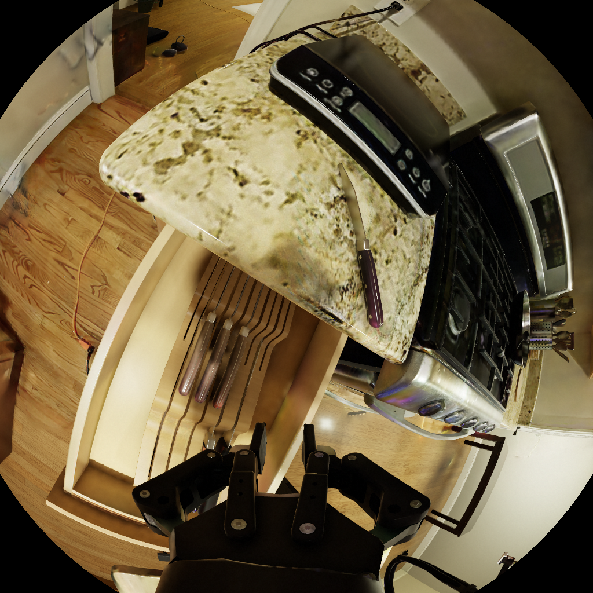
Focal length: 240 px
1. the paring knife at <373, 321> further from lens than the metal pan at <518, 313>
No
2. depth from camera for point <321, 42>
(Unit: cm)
19.5
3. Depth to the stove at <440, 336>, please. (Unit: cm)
29.1
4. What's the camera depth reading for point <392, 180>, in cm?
25.9
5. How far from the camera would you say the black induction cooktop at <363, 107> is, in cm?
21.8
